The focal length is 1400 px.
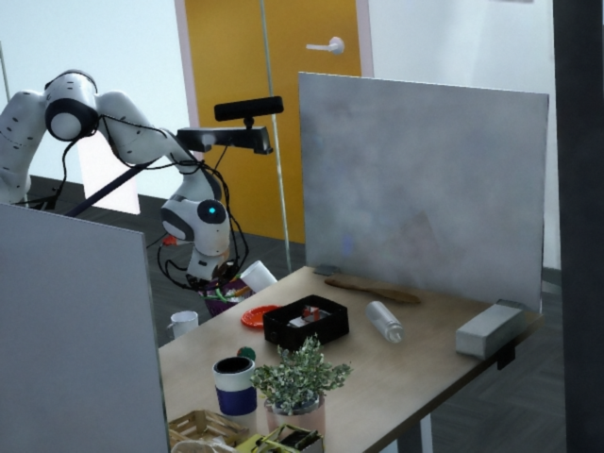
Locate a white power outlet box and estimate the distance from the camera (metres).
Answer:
[501,327], 3.221 metres

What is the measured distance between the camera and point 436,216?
3542mm

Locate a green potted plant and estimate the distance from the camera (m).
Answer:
(307, 389), 2.844 m

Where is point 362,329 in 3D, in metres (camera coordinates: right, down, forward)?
(0.148, 0.252, 3.406)

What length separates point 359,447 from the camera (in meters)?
2.86

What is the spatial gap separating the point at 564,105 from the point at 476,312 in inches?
22.30

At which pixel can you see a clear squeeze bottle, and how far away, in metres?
(374, 313), 3.384 metres

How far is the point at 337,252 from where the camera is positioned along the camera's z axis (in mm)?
3766

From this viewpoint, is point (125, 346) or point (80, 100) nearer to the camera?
point (125, 346)

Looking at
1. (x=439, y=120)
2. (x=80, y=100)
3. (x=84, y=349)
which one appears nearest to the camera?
(x=84, y=349)

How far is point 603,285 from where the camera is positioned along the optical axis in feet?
10.88

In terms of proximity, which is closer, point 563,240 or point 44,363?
point 44,363

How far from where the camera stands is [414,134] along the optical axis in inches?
138.42

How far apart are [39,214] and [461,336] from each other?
1.15m

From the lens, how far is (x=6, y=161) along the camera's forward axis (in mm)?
3283

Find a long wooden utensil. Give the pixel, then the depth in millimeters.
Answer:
(409, 300), 3525 millimeters

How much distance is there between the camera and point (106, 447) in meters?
2.55

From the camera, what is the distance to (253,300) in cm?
364.2

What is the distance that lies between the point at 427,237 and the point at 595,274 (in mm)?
462

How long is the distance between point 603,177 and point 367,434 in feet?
2.76

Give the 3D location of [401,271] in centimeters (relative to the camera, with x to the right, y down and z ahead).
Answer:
(26.0, 11.7, 365.3)
